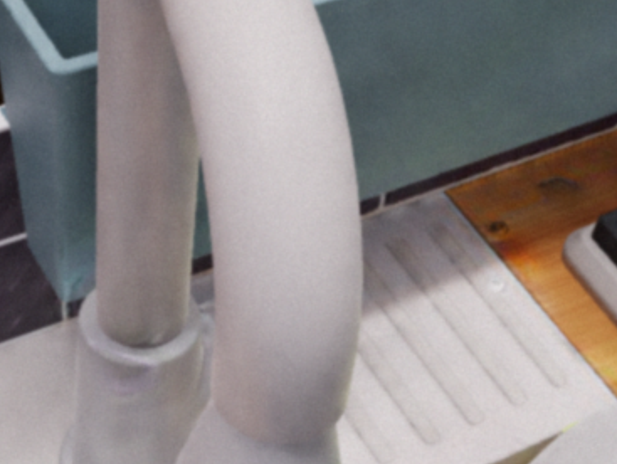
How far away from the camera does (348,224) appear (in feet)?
0.824

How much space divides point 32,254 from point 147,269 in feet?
0.329

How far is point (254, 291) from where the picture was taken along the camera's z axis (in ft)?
0.818

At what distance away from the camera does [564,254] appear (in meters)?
0.559

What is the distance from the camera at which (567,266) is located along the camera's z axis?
0.558m

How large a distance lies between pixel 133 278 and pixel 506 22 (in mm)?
142

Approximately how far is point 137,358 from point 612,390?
0.611 feet

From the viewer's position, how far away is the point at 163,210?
1.256 feet

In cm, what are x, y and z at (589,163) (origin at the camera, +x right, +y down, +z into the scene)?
(11.2, -2.7, 60.0)

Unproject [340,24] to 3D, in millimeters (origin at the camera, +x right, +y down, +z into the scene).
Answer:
(9, -56, 412)

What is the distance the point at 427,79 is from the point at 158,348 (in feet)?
0.387

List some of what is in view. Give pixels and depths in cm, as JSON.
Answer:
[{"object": "faucet", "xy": [279, 135], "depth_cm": 24.5}]

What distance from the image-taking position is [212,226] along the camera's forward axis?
254 millimetres

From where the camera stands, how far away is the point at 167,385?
0.426m

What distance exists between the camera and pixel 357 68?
0.435m
